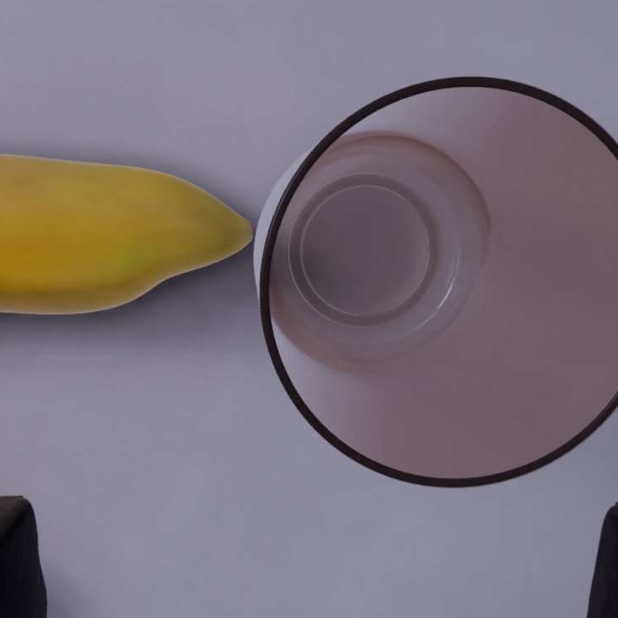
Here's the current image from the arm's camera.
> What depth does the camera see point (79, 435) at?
248 millimeters.
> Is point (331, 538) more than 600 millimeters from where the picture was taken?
No.
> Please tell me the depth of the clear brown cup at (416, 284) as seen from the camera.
249 millimeters.
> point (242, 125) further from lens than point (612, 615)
Yes.
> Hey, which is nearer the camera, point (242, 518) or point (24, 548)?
Point (24, 548).
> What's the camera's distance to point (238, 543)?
257 millimeters.
